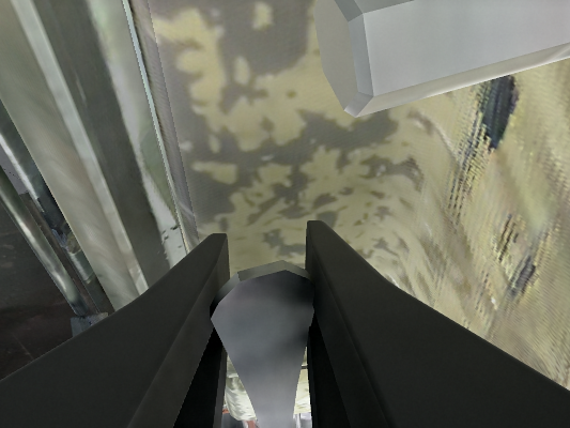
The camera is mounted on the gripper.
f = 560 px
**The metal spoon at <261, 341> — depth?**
3.5 inches

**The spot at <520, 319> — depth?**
5.9 inches

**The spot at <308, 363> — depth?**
3.7 inches

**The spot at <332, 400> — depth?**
3.3 inches

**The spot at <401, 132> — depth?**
5.3 inches

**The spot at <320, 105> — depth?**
4.8 inches

